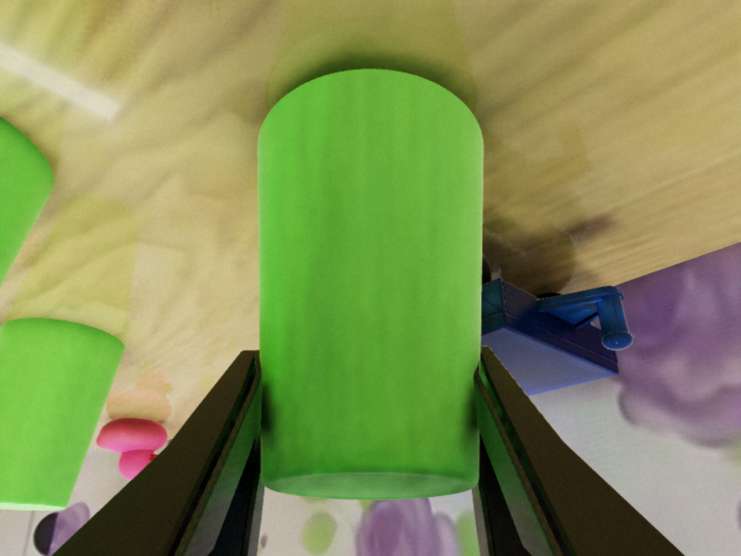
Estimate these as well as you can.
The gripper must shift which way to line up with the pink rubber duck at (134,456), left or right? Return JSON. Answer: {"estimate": "left"}
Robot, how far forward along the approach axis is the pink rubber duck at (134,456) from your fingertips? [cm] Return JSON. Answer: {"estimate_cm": 15.8}
